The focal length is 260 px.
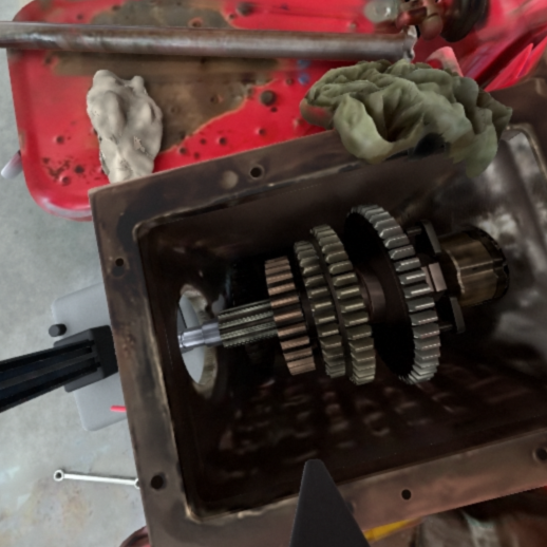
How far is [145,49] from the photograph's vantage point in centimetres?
26.0

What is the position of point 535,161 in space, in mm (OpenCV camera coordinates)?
(202, -87, 184)

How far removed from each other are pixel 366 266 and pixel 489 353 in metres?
0.191

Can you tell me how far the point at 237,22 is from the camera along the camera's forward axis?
0.270m

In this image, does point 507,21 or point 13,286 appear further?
point 13,286

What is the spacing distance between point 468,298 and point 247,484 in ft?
0.876

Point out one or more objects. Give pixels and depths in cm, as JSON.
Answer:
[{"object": "pry bar", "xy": [227, 46], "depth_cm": 24.7}, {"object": "green rag", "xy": [360, 92], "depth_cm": 17.8}, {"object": "steel gear shaft assembly", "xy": [337, 277], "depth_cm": 22.0}, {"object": "spanner", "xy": [101, 477], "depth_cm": 109.2}]

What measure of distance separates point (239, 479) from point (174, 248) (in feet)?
0.745

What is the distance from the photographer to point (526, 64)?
20.5 cm

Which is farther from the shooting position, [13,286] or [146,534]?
[13,286]

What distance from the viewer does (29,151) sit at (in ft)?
0.905

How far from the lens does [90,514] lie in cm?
110.0

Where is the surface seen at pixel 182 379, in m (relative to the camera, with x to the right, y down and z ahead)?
(-0.080, 0.094, 0.249)

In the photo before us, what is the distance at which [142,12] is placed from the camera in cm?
27.9

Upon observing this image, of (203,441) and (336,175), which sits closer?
(336,175)

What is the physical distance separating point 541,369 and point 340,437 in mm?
203

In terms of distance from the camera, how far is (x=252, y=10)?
0.884 feet

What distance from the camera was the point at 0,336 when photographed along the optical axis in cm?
116.6
